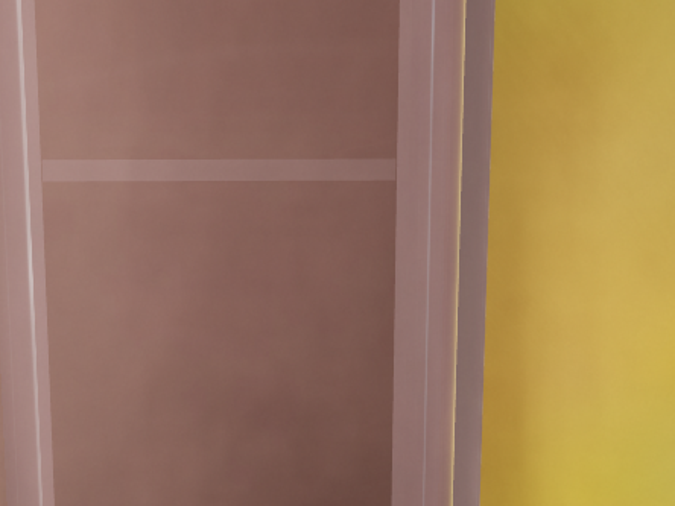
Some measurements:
- the spot at pixel column 637, row 480 camera distance: 253 millimeters
- deeper of the spot at pixel column 520, row 274 and the spot at pixel column 367, row 388: the spot at pixel column 520, row 274
- Euclidean the spot at pixel column 9, row 195–the spot at pixel column 114, row 366: 17 millimeters
- 3D dist the spot at pixel column 637, row 480 to the spot at pixel column 72, row 55: 165 millimeters
- the spot at pixel column 114, row 366 depth value: 122 millimeters
- the spot at pixel column 561, row 152 camera range: 243 millimeters
- the spot at pixel column 9, row 195 camera depth: 120 millimeters
